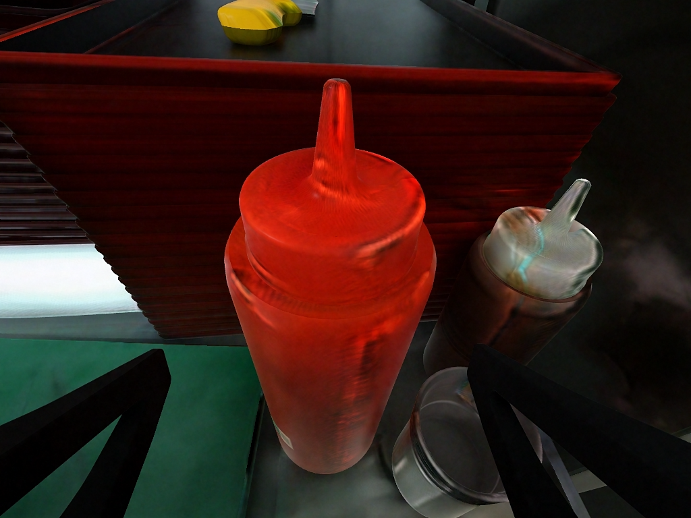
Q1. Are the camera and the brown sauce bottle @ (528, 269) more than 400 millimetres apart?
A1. Nope.

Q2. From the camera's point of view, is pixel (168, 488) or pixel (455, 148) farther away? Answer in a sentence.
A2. That would be pixel (168, 488).

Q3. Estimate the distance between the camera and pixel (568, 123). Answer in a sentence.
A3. Its depth is about 174 millimetres.

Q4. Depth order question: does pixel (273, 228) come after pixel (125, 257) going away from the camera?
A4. Nope.

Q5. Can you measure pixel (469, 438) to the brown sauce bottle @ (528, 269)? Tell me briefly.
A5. About 138 millimetres, straight-line.

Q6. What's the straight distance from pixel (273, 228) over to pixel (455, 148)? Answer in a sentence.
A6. It comes to 133 millimetres.

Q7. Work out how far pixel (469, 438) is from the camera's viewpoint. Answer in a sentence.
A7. Pixel (469, 438) sits about 227 millimetres away.

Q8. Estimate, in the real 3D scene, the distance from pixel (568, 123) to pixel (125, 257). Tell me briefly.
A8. Around 279 millimetres, point to point.

